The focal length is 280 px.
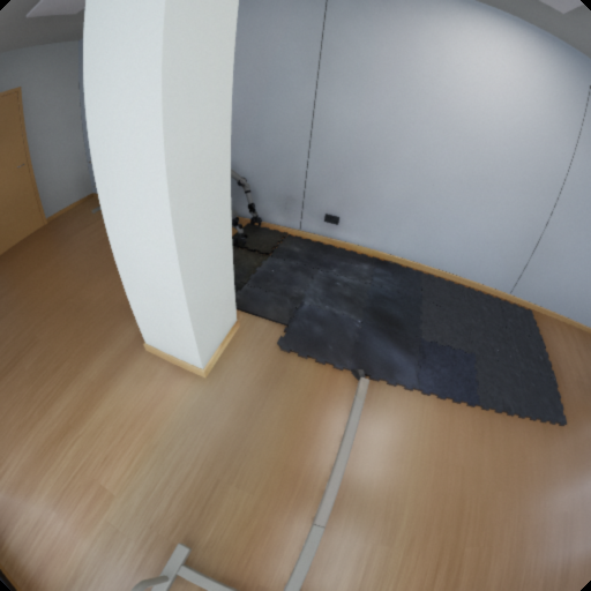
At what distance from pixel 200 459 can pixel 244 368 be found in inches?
24.63

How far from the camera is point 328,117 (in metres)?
2.15

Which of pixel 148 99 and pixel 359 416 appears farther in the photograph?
pixel 359 416

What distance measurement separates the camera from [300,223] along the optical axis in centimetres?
291.2

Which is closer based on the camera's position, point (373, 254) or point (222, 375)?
point (222, 375)

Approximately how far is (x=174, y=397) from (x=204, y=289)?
0.68 meters

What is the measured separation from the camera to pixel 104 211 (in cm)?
104.6

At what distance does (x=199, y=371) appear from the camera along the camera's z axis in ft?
5.12

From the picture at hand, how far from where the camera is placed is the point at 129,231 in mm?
1064

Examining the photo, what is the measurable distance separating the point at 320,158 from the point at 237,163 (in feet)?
2.96

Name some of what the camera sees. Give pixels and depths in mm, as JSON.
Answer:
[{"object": "dark interlocking floor tile", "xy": [268, 239], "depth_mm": 2807}]

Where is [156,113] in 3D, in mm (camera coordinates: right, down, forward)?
(-448, -585, 702)

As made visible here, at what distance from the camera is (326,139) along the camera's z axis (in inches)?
89.99

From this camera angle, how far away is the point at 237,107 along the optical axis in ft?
7.63

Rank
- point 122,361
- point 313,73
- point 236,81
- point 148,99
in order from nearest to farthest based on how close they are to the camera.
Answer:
point 148,99, point 122,361, point 313,73, point 236,81

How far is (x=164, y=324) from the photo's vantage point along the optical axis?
140.8 cm

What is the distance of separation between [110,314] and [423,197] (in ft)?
9.31

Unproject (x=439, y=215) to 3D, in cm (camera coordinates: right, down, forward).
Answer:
(134.2, -74.9, 233.5)
